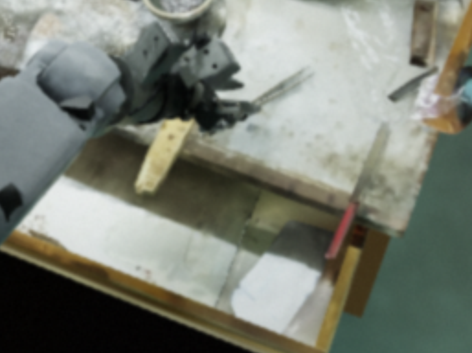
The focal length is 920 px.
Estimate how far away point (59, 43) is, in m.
0.905
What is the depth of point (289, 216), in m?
1.215
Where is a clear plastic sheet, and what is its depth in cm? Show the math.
Pixel: (368, 30)
Opposite edges: (341, 66), (400, 57)
Size in pixels = sqrt((400 - 341)**2 + (66 - 57)**2) = 60 px
Physical size ~ 7.7 cm
Distance = focal length * physical size / size in pixels = 920 * 7.7 / 60 = 118.1 cm
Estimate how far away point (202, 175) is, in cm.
124.9
